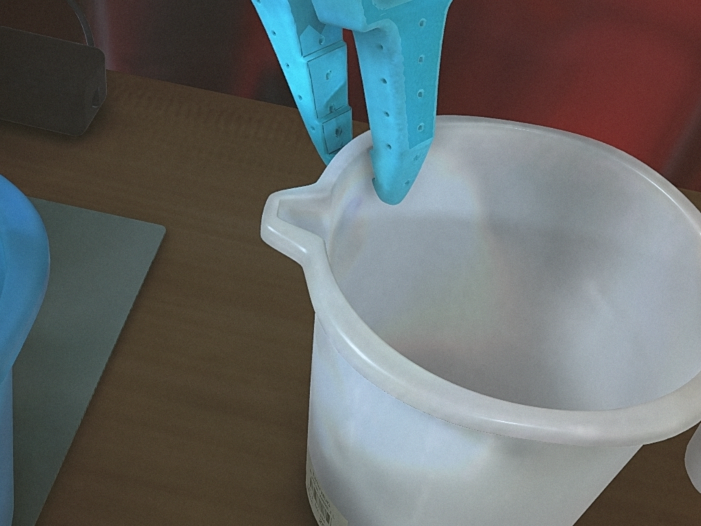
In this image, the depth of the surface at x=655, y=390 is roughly 28.8 cm.
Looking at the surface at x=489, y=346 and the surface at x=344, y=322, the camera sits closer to the surface at x=344, y=322.
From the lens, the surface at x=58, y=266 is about 39.9 cm away.
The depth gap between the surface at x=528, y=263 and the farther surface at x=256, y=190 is 11.9 cm.
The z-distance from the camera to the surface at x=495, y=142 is 30.6 cm.
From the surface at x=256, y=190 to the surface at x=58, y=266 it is 9.7 cm.
